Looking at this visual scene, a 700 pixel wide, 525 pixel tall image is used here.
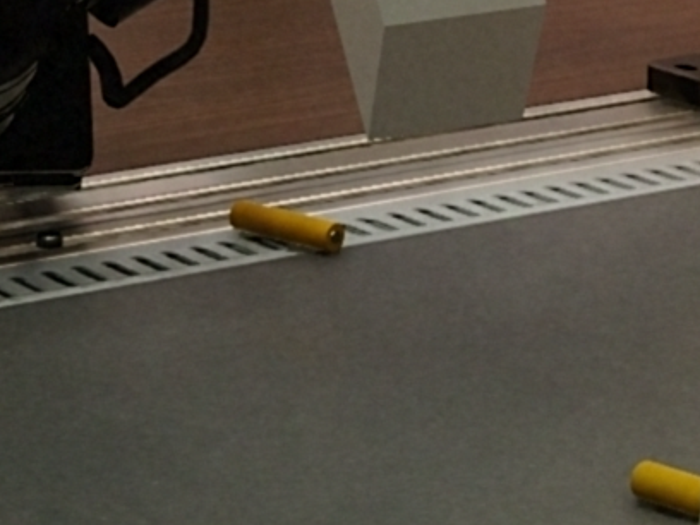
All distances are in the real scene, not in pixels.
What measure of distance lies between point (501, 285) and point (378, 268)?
4.4cm

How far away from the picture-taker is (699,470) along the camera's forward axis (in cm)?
105.0

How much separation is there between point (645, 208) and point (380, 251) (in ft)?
0.355

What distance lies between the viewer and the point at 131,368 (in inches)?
44.85

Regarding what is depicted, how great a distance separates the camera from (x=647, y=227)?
1.296m

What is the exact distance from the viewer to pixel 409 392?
3.668 feet

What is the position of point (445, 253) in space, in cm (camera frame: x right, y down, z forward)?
(3.1, -0.3, 126.3)

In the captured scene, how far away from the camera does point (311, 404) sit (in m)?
1.106

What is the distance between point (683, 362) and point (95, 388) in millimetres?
176

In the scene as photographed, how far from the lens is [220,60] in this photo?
5.064 ft

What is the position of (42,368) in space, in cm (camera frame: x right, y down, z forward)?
(-9.1, 3.1, 113.9)

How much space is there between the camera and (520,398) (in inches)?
43.78

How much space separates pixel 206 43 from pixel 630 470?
0.560m

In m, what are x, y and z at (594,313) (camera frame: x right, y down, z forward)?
(0.076, 0.016, 1.197)

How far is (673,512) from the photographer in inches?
40.06

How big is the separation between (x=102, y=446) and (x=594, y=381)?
15.4 centimetres

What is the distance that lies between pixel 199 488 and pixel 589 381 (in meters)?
0.147

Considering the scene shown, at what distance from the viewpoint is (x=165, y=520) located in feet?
3.312
